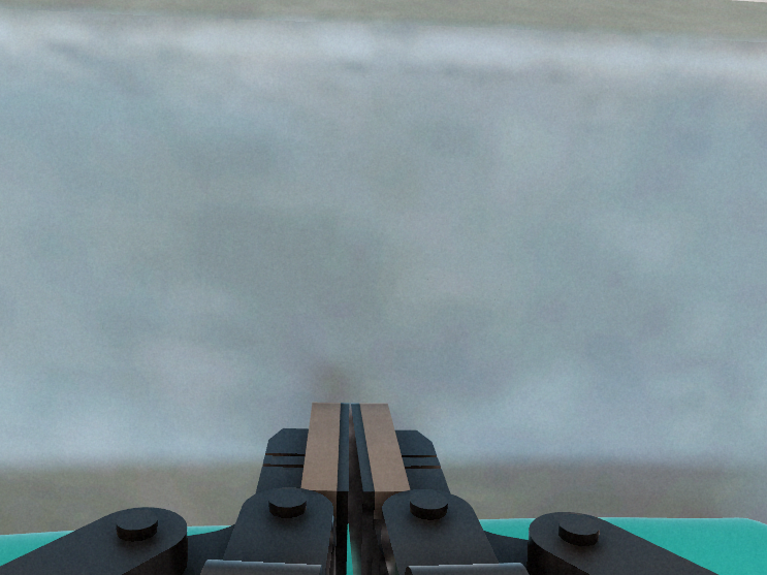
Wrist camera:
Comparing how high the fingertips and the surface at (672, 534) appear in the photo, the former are higher.
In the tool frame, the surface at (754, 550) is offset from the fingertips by 0.077 m right, 0.021 m down and 0.009 m forward.
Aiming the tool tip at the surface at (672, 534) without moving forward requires 0.063 m right and 0.020 m down.
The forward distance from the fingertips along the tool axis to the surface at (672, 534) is 0.013 m.
